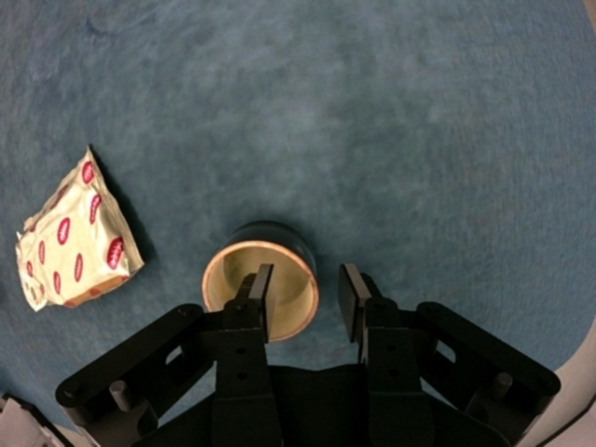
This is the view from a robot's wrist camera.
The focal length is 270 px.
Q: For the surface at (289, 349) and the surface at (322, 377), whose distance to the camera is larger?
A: surface at (289, 349)
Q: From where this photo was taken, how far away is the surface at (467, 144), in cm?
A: 14.3
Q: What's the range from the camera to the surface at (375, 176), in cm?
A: 14.9
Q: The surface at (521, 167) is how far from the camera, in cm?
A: 14.5
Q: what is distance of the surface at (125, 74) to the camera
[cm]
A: 13.2
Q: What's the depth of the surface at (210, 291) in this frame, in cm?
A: 13.0
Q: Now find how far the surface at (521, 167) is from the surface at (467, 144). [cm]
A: 5.4
